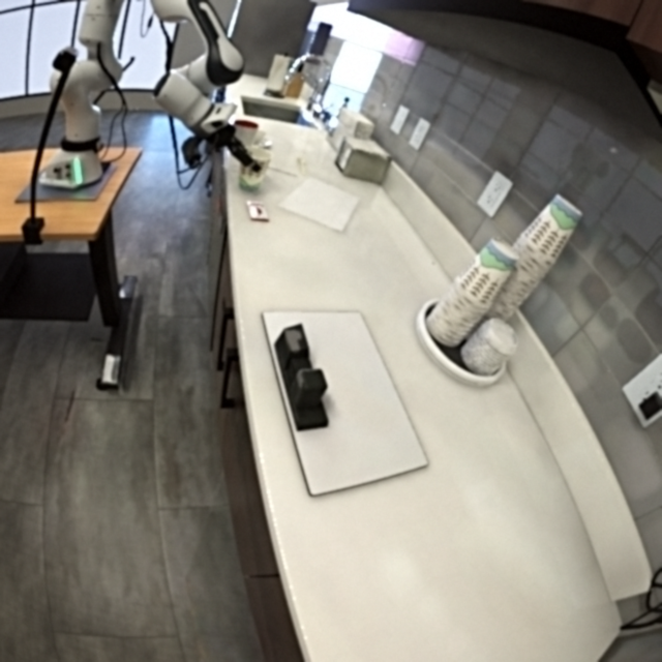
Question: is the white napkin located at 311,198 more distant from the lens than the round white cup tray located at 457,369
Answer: Yes.

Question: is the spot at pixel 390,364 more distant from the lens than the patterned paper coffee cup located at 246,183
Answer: No.

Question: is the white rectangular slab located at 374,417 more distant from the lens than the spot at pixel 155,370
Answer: No.

